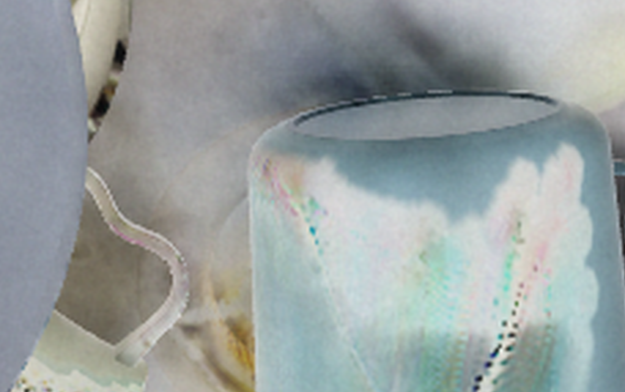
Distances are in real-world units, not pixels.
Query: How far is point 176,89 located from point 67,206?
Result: 15.2cm.
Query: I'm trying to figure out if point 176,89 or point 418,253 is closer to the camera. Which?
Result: Point 418,253.
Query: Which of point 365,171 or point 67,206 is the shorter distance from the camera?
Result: Point 67,206.
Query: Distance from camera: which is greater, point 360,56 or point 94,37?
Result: Point 360,56.
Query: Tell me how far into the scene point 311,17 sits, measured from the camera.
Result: 25.8cm.
